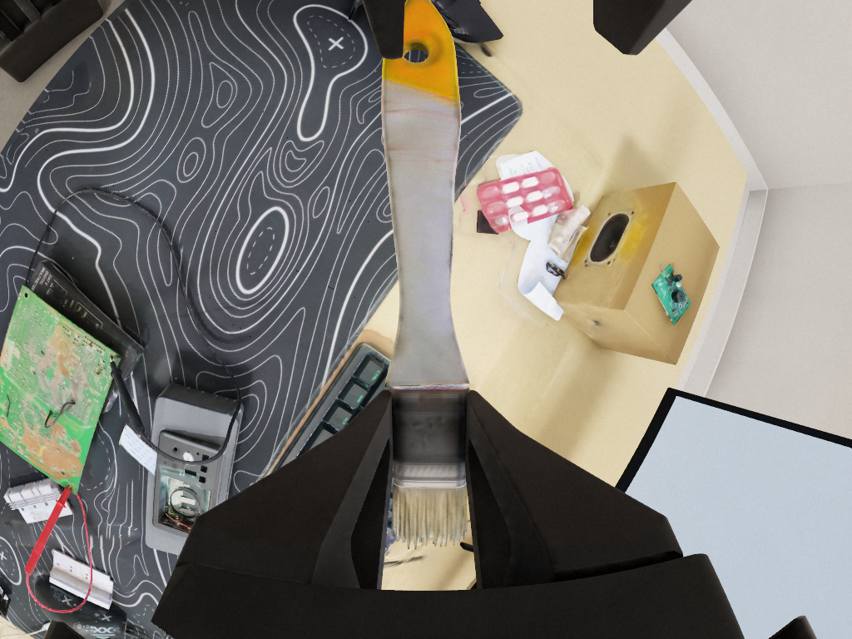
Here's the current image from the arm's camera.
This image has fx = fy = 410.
Question: Along the gripper's pointing direction, how far is the fingertip plane from the green circuit board located at <671, 284>?
a. 0.22 m
b. 0.47 m
c. 0.10 m
Answer: a.

Question: How big is the sideways gap from the hand to the white paper located at <529, 284>, and which way?
a. 0.11 m to the right
b. 0.11 m to the left
Answer: a.

Question: Am I, at my fingertips, closer than 0.24 m to the large green circuit board located at <54, 373>?
a. No
b. Yes
Answer: a.

